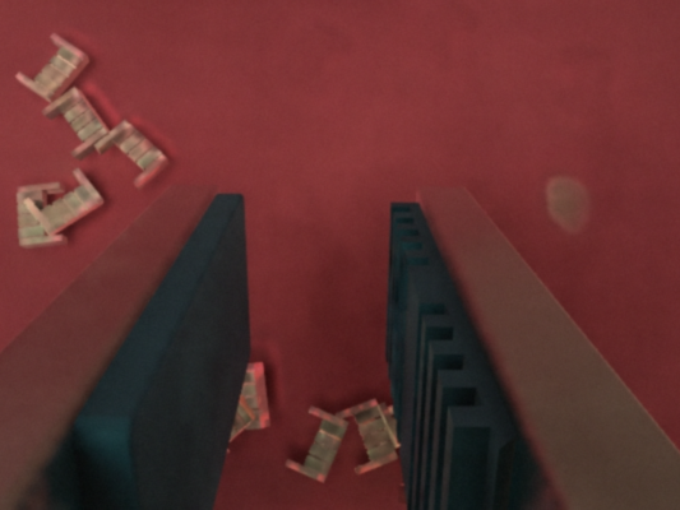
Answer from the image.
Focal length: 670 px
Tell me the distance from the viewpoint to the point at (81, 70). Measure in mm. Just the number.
133
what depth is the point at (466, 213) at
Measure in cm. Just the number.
6.8
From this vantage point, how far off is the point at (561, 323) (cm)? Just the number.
4.5
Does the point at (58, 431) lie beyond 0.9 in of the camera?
Yes.
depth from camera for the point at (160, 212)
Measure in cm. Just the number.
6.8
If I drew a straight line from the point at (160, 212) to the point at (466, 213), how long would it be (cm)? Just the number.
3.1
